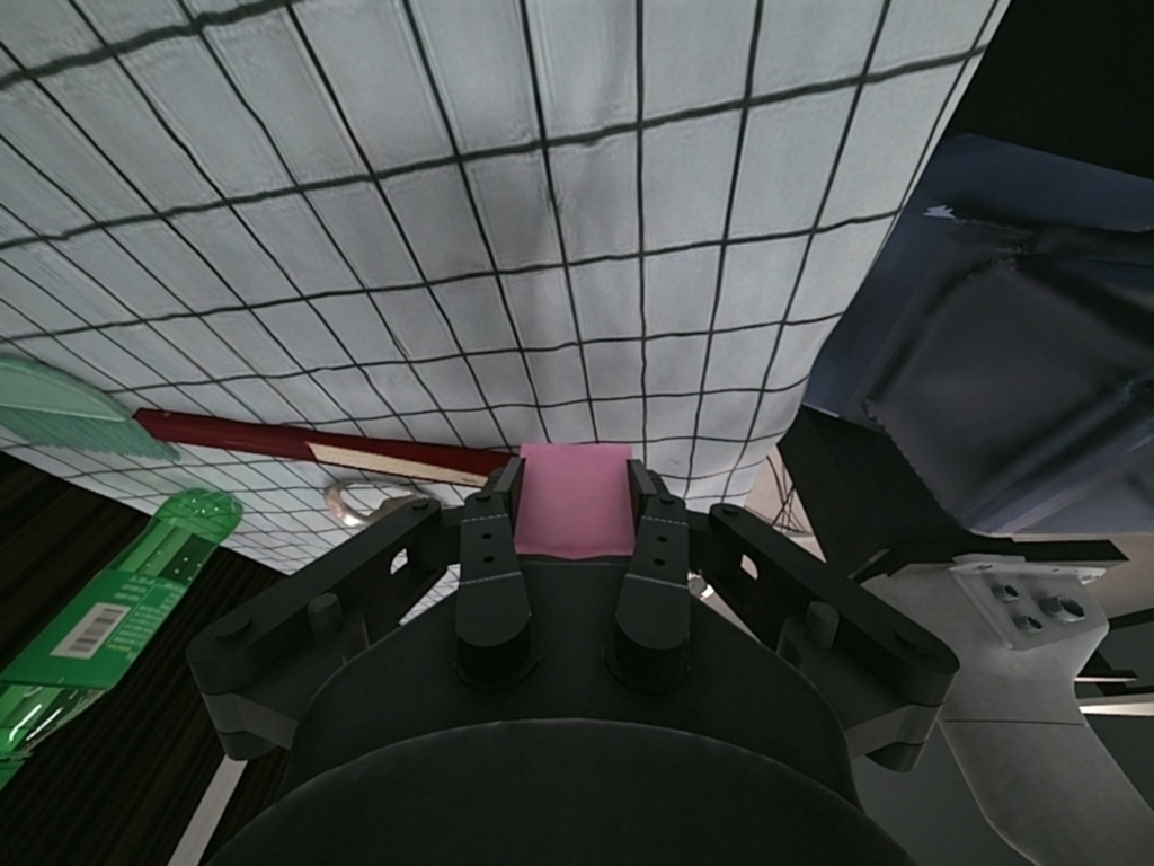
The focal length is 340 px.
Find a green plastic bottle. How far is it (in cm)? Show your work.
Position in the image: (120, 604)
Edge pixels: (79, 593), (140, 651)
Apparent span = √((140 - 79)² + (651 - 593)²) = 84 px
Physical span ≈ 6.9 cm
Depth = focal length · physical span / apparent span = 340 · 6.9 / 84 = 27.9 cm
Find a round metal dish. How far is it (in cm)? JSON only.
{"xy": [363, 521], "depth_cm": 40.4}
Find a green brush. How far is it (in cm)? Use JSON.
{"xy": [85, 416], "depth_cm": 27.4}
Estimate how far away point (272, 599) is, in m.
0.069
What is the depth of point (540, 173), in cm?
14.1
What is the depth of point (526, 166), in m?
0.141
